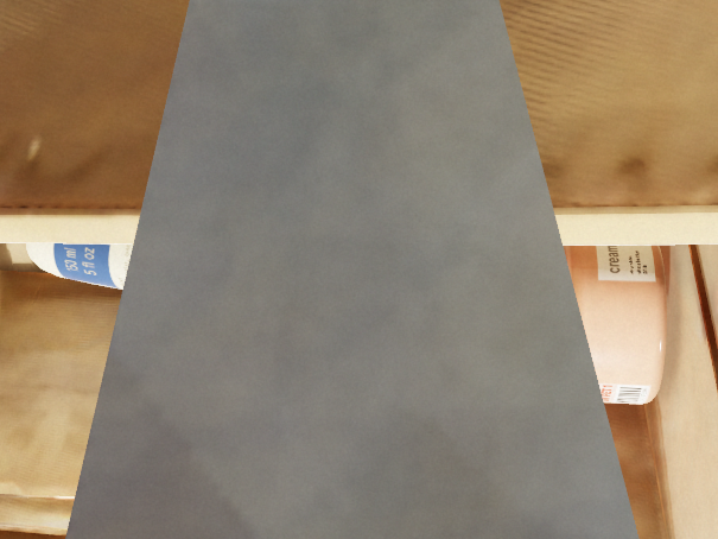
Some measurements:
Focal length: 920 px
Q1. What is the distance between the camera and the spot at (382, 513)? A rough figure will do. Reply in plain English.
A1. The distance from the camera to the spot at (382, 513) comes out to 9 centimeters.

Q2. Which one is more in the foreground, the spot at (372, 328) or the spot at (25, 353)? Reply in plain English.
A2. Of the spot at (25, 353) and the spot at (372, 328), the one nearer the lens is the spot at (372, 328).

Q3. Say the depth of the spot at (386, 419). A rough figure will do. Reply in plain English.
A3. The estimated depth of the spot at (386, 419) from the camera is 9 centimeters.

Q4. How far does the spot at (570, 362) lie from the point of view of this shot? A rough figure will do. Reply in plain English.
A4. Seen from the camera, the spot at (570, 362) lies at a depth of 10 centimeters.

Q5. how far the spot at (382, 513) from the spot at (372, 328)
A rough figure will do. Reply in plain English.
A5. The 3D distance between the spot at (382, 513) and the spot at (372, 328) comes to 2 centimeters.

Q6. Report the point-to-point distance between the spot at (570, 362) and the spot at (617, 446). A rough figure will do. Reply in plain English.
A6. Measured point to point, the spot at (570, 362) and the spot at (617, 446) are 44 centimeters apart.

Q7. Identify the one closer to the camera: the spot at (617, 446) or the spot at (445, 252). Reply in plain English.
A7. When the spot at (617, 446) and the spot at (445, 252) are compared by distance to the camera, the closer is the spot at (445, 252).

